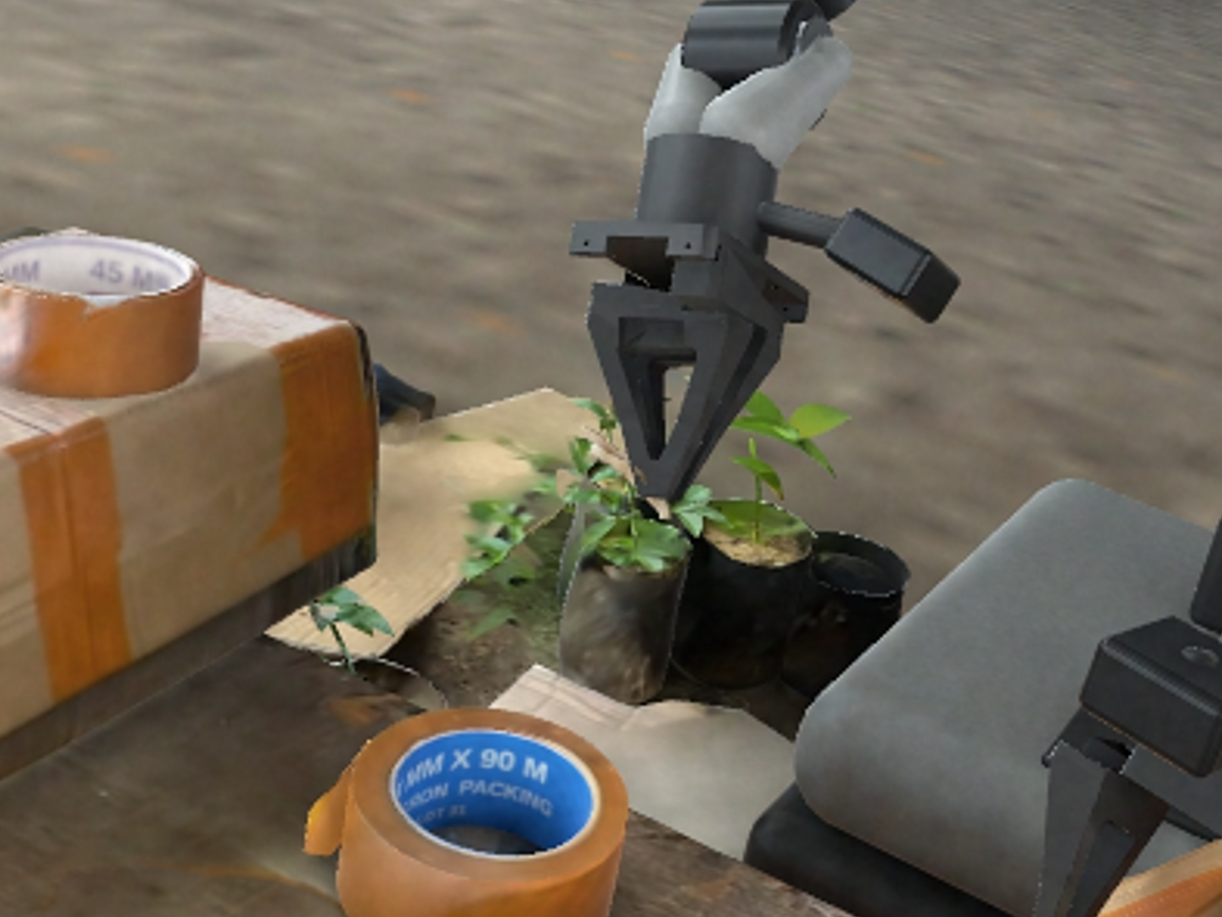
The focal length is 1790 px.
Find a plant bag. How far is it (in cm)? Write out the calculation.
Pixel: (614, 660)
Edges: (566, 597), (674, 619)
Apparent size = sqrt((674 - 566)**2 + (619 - 597)**2) = 110 px
Real size ~ 8.0 cm
Distance from the camera = focal length * real size / apparent size = 1790 * 8.0 / 110 = 130.2 cm
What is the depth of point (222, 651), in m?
0.78
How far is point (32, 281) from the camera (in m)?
0.76
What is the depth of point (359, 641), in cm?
125.5
